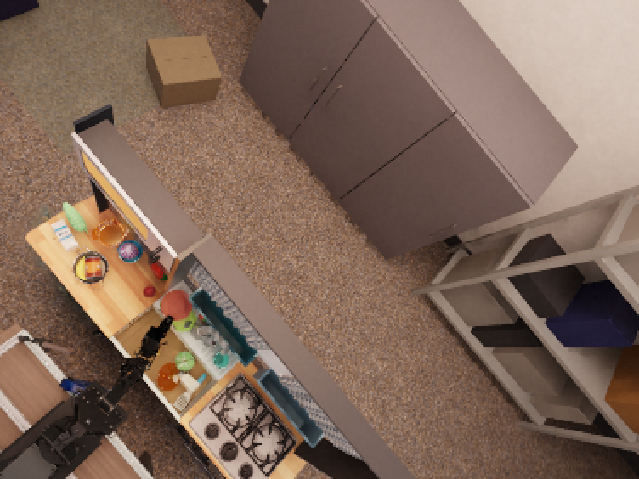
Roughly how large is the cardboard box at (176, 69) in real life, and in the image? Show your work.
True size ≈ 35.3 cm
Opposite edges: (148, 74), (217, 64)
Size in the image = √((217 − 148)² + (74 − 64)²) = 70 px
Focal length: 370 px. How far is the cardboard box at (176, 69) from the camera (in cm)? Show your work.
Distance = focal length × true size / size in the image = 370 × 35.3 / 70 = 186.6 cm
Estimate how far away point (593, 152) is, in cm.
150.0
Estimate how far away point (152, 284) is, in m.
1.192
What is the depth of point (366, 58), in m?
1.435
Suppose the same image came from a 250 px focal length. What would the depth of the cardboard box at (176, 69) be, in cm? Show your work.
Distance = focal length × true size / size in the image = 250 × 35.3 / 70 = 126.1 cm
